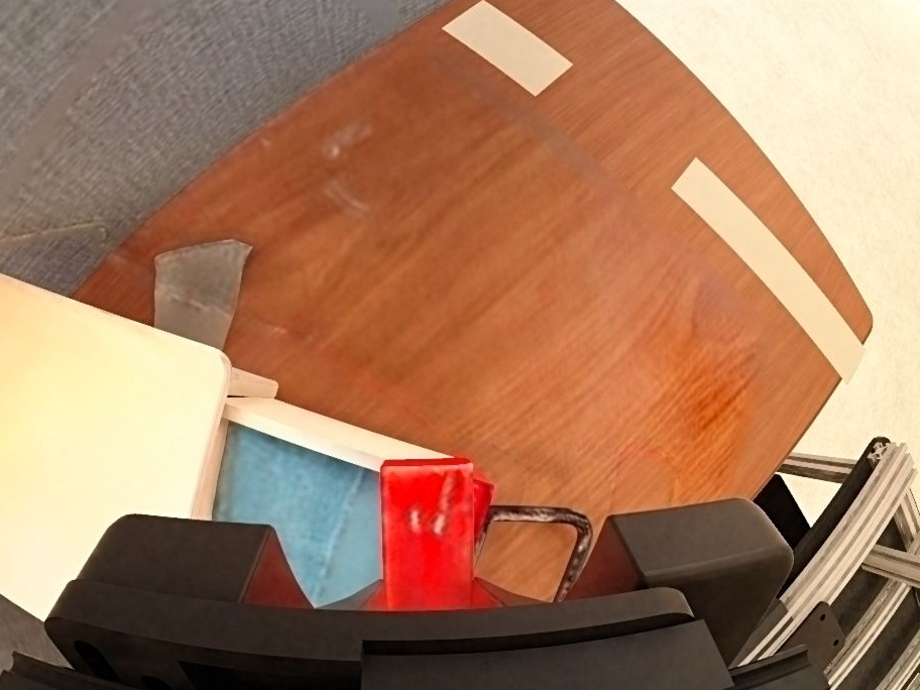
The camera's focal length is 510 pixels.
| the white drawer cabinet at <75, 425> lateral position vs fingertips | Left 140mm |
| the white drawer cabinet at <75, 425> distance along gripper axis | 41mm |
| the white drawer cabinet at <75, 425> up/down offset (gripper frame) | Up 31mm |
